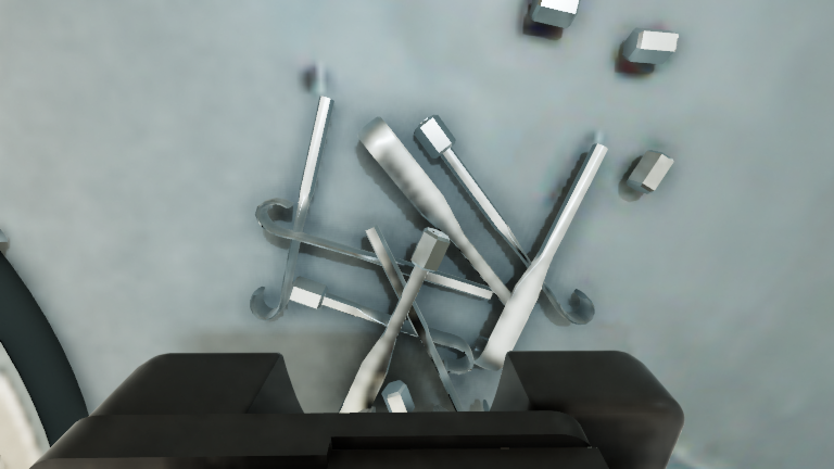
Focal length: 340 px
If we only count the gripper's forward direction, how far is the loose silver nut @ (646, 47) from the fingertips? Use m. ~0.023 meters
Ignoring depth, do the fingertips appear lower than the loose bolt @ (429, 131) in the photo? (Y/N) Y
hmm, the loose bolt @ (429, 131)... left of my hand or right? right
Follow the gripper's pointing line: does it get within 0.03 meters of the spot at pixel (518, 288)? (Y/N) N
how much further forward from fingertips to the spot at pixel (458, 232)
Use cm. ~0.9 centimeters
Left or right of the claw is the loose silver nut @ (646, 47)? right
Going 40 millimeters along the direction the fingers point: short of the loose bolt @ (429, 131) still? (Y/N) N
